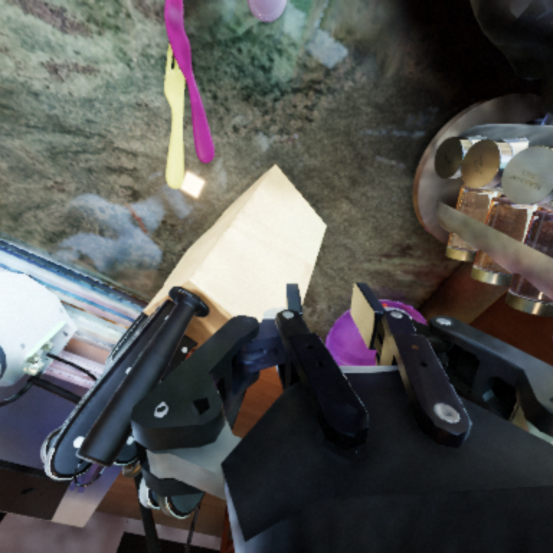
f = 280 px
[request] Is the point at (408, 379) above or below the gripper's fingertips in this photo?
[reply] In the photo, the point at (408, 379) is below the gripper's fingertips.
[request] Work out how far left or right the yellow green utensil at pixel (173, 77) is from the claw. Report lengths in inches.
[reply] Just about 5.6 inches left.
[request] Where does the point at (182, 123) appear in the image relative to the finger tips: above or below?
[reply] The point at (182, 123) appears above the finger tips in the image.
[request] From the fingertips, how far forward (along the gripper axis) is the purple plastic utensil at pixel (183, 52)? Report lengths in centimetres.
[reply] The purple plastic utensil at pixel (183, 52) is 23.1 centimetres ahead.
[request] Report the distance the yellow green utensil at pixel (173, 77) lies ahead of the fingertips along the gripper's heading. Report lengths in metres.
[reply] Around 0.238 metres to go.
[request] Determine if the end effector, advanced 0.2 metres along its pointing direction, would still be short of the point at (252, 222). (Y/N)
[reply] N
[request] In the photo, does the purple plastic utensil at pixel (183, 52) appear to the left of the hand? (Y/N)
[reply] Y
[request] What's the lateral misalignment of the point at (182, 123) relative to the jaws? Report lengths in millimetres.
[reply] Looks like 141 millimetres left.
